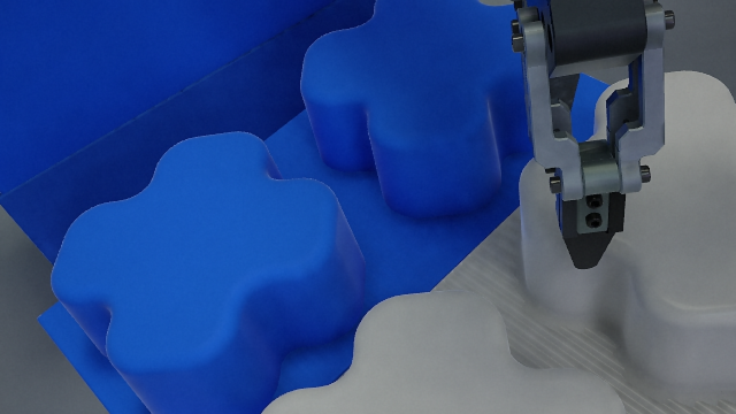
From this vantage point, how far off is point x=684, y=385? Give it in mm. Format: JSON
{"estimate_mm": 306}

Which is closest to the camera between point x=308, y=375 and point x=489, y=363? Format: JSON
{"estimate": "point x=489, y=363"}

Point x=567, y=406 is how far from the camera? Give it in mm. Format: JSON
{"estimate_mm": 262}

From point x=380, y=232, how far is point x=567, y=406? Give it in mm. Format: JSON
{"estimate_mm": 155}

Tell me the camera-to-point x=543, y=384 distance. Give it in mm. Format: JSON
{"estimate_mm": 269}

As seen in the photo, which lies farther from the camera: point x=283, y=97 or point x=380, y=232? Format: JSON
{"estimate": "point x=283, y=97"}

